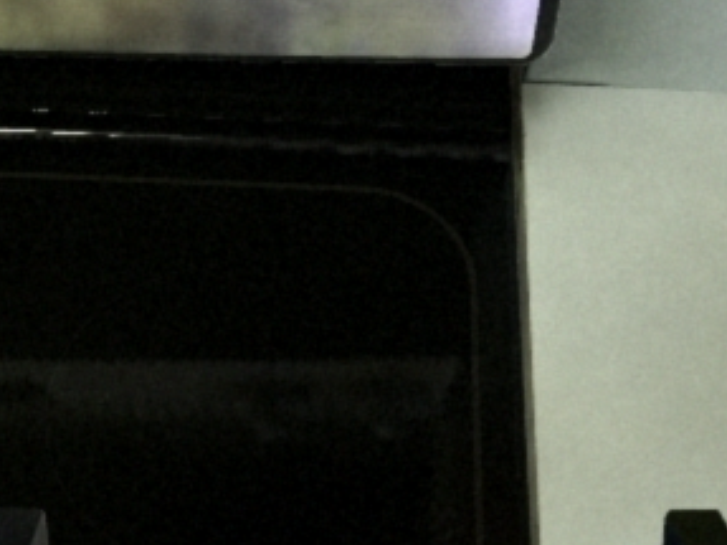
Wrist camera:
Query: Along the viewing direction, how far away is the surface at column 520, row 6, in millimeters? Reply in plain English.
Result: The surface at column 520, row 6 has a depth from the camera of 564 millimeters.
Query: Measured from the camera, is the surface at column 160, row 201 farther than the surface at column 181, row 543? Reply YES or NO.
Result: YES
Query: Let me know the depth of the surface at column 497, row 19. Give it in millimeters. Reply in plain English.
Result: From where the picture was taken, the surface at column 497, row 19 is about 567 millimeters away.
Query: depth of the surface at column 662, row 158
Give it in millimeters. Reply in plain English.
Result: From where the picture was taken, the surface at column 662, row 158 is about 714 millimeters away.
